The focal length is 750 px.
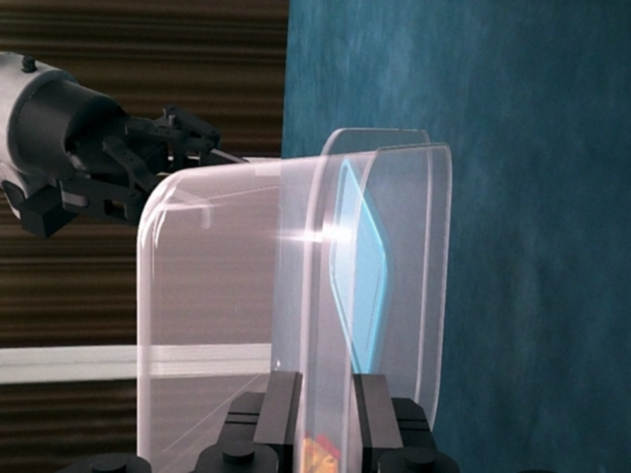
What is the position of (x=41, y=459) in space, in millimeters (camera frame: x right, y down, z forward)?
(-389, 317, 1073)

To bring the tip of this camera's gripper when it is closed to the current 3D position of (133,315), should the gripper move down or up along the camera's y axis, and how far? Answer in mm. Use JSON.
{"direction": "down", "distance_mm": 89}

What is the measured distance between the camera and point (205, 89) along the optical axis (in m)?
1.449

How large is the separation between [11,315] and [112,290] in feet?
0.522

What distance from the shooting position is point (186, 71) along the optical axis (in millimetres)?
1436

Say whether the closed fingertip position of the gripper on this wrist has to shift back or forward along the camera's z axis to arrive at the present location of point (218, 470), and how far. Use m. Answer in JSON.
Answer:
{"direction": "back", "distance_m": 0.043}

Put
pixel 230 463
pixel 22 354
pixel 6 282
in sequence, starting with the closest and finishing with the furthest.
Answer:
pixel 230 463, pixel 22 354, pixel 6 282

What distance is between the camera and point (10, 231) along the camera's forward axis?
1.315m

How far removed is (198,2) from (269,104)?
0.230 m

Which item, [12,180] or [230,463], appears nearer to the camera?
[230,463]

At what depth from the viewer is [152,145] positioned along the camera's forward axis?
1.888 ft

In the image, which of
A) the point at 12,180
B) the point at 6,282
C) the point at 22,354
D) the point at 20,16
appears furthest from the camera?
the point at 20,16

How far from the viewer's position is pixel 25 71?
0.576 m

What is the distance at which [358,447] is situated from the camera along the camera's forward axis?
0.130 m

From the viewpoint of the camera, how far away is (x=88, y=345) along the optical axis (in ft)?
3.822

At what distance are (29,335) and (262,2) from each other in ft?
2.431

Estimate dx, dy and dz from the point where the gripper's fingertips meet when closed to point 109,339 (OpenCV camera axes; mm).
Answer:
(-323, 122, 1026)

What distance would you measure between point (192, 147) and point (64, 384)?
69.7cm

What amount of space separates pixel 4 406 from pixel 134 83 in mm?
633

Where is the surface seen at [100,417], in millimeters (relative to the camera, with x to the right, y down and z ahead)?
(-319, 269, 1121)

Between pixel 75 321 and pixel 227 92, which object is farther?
pixel 227 92

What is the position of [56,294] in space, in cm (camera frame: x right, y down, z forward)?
(-42.2, 9.4, 123.0)

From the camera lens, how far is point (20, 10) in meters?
1.368

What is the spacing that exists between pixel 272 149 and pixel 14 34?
51.5 centimetres

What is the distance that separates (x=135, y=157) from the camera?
1.807 feet

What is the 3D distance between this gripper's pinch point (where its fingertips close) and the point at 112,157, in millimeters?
444

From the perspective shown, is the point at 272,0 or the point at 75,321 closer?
the point at 75,321
